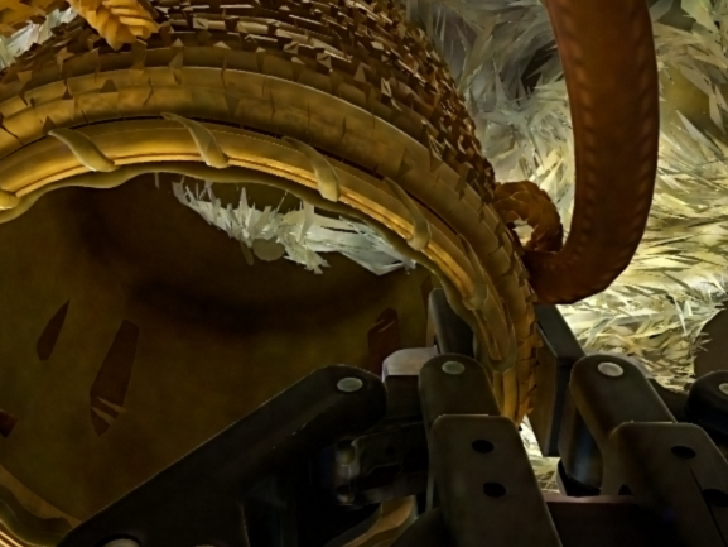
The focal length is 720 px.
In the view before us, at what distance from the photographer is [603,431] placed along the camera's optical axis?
10.9cm

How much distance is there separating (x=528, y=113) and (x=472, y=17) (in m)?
0.031

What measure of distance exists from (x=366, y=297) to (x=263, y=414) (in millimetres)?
139

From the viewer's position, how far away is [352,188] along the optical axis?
0.109m

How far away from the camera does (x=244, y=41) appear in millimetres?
119

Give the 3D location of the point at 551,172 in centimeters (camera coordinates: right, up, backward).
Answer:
(5.8, 3.1, -22.0)

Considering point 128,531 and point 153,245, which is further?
point 153,245

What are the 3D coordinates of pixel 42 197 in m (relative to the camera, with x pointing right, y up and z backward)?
(-0.092, 0.022, -0.203)

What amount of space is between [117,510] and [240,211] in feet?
0.472

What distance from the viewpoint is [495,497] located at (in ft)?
0.282

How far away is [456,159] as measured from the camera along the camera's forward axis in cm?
13.1

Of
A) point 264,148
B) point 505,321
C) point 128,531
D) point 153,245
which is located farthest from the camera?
point 153,245

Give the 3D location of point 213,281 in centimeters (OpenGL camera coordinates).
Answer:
(-5.1, -0.3, -24.3)

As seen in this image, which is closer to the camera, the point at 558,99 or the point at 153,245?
the point at 558,99

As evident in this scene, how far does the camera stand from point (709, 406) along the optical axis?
0.117m

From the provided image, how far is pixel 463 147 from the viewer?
139 mm

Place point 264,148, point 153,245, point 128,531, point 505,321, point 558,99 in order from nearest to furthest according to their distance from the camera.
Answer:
point 128,531, point 264,148, point 505,321, point 558,99, point 153,245

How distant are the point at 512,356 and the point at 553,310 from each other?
0.100ft

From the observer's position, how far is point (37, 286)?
19.4 centimetres

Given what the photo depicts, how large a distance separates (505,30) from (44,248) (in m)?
0.144

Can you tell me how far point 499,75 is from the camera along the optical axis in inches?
8.31

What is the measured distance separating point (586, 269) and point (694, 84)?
0.381ft

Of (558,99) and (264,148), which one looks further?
(558,99)
